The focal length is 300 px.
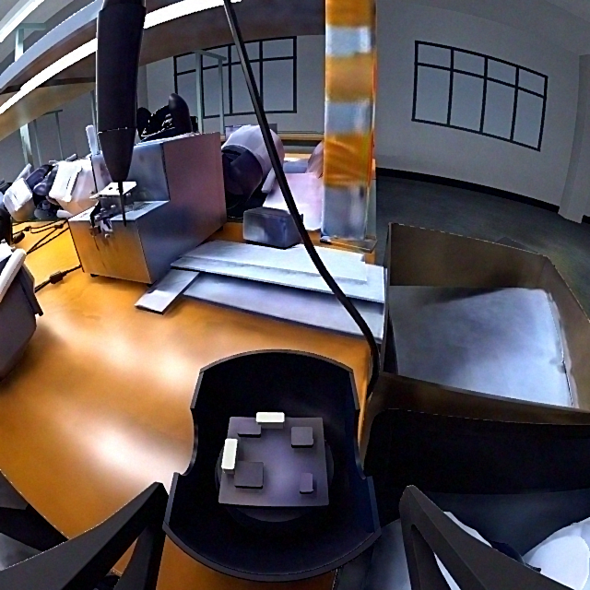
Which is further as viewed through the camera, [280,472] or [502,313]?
[502,313]

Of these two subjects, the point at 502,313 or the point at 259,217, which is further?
the point at 502,313

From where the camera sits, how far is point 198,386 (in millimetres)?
123

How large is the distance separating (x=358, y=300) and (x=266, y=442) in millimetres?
174

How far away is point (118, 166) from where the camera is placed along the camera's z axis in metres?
0.207

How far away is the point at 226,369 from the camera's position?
0.139m

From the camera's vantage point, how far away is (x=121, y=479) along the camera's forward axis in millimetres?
124

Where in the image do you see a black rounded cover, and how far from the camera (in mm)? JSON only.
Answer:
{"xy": [262, 448], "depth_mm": 113}

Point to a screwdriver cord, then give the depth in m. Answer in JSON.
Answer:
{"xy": [375, 367], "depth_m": 0.199}

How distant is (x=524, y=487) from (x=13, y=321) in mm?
630

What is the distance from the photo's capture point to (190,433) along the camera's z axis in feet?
0.511

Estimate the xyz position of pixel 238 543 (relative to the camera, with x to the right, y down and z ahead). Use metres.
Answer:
(-0.023, 0.101, 0.090)

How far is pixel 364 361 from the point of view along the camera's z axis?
207mm

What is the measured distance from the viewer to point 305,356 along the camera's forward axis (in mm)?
140

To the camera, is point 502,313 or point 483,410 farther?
point 502,313

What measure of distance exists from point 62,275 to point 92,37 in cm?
56.0

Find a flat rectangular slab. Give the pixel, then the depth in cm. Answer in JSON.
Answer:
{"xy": [163, 297], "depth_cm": 26.3}

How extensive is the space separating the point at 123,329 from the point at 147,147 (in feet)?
0.606

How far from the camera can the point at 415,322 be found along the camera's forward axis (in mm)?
596

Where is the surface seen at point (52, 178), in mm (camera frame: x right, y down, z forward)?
(-516, -248, 448)
